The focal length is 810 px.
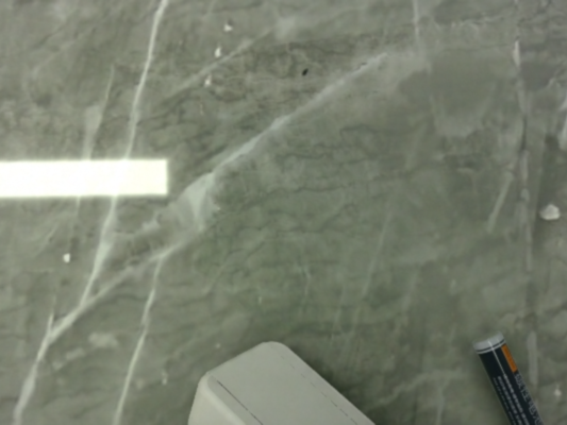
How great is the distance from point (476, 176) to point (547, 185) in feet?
0.084

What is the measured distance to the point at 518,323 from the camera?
27.9 centimetres

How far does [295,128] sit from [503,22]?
8.4 centimetres

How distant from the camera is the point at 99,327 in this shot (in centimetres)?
26.3

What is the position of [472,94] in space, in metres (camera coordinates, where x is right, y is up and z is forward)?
(0.066, 0.041, 0.284)

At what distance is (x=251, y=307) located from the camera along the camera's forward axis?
0.269 m

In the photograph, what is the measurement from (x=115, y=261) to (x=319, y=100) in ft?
0.288

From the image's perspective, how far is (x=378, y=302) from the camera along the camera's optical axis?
274 mm

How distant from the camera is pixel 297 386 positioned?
0.235 metres

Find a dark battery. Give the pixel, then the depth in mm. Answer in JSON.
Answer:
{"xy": [506, 384], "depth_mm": 266}

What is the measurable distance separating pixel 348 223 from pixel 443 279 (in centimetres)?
3.8

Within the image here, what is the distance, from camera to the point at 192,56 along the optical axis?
0.274 meters

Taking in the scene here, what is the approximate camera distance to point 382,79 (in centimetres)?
28.1

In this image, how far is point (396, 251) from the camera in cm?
27.6

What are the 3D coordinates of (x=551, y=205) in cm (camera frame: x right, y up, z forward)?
(9.3, 0.2, 28.4)
